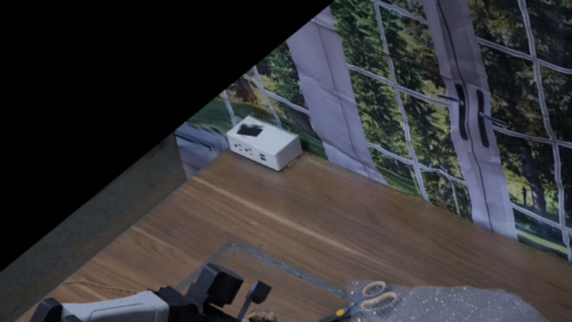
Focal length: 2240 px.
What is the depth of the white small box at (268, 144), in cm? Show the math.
Physical size ≈ 14.9 cm
Edges: (231, 128), (296, 157)
Size in the image = √((296 − 231)² + (157 − 128)²) = 71 px
Distance from the camera = focal length × physical size / size in the image = 2240 × 14.9 / 71 = 470.1 cm
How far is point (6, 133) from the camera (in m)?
1.927
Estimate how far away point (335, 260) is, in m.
4.166
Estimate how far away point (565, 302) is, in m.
3.944
